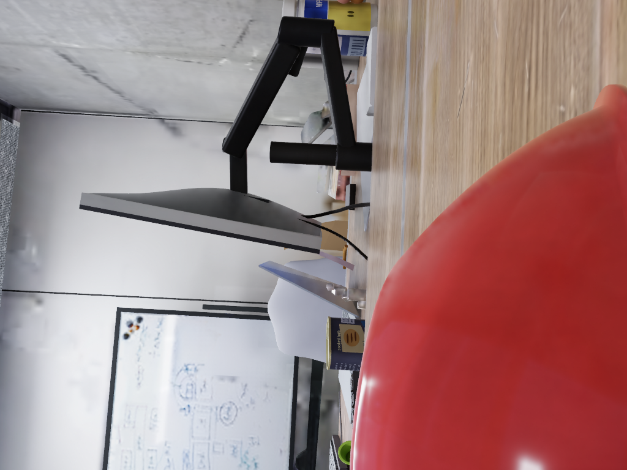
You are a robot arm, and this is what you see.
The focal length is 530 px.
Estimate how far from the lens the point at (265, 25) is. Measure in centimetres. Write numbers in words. One hundred sixty centimetres
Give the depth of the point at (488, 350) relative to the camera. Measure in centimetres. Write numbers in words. Eight centimetres
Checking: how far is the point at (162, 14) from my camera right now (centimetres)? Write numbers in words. One hundred fifty-seven centimetres
